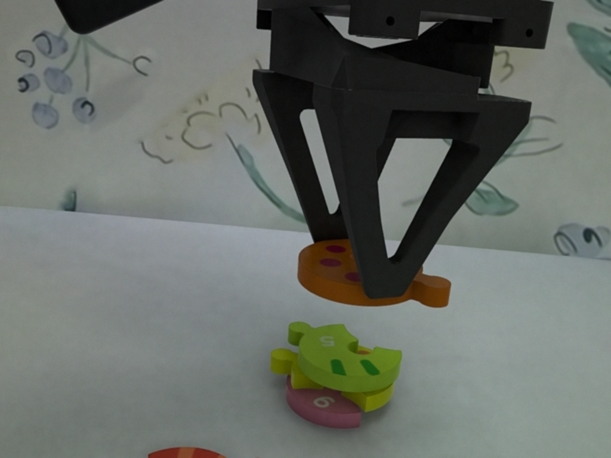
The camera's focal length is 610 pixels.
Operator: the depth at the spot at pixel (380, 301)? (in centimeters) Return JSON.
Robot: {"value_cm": 22.1}
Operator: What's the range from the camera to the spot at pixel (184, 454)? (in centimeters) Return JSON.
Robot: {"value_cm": 23.8}
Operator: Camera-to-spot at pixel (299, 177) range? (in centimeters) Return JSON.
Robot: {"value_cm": 24.9}
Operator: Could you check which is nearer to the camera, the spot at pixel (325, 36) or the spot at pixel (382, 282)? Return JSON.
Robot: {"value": "spot at pixel (325, 36)"}
